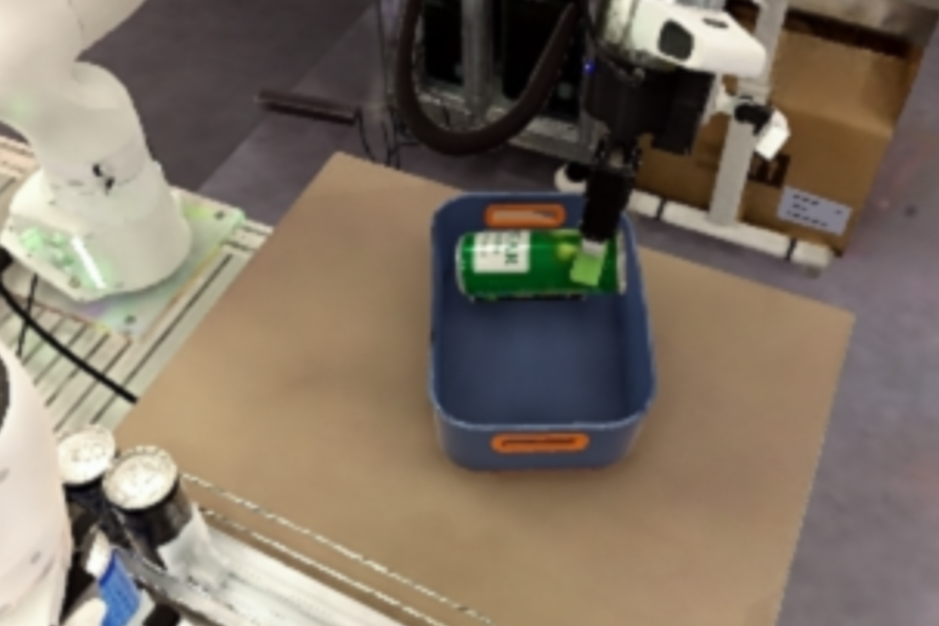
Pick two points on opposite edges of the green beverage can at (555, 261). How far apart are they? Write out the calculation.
Physical size: about 13.3 cm
Edges: (455, 264), (625, 260)
Size in pixels = sqrt((625 - 455)^2 + (264 - 260)^2) = 170 px
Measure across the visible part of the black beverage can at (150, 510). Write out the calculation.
Physical size: about 5.2 cm
Edges: (121, 525), (186, 493)
Size in pixels = sqrt((186 - 121)^2 + (525 - 493)^2) = 72 px
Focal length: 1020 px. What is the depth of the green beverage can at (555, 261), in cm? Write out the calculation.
Depth = focal length * physical size / size in pixels = 1020 * 13.3 / 170 = 79.8 cm
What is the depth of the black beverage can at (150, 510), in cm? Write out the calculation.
Depth = focal length * physical size / size in pixels = 1020 * 5.2 / 72 = 73.7 cm
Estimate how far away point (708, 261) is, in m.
2.314
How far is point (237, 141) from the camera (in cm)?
252.7
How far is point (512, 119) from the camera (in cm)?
76.2
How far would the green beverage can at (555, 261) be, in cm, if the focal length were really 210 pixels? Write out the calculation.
Depth = focal length * physical size / size in pixels = 210 * 13.3 / 170 = 16.4 cm
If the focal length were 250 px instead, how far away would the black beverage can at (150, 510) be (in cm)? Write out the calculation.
Depth = focal length * physical size / size in pixels = 250 * 5.2 / 72 = 18.1 cm
